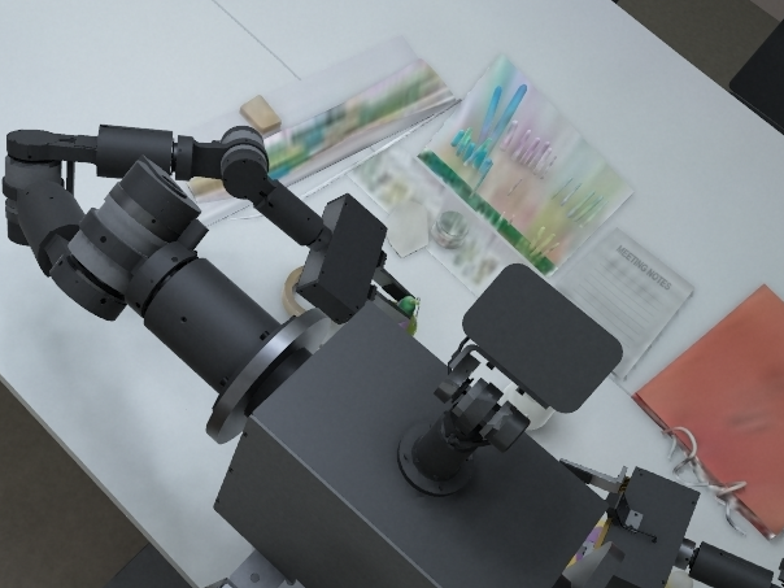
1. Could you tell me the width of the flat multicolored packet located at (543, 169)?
0.34 metres
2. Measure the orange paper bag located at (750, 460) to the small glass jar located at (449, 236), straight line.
0.58 metres
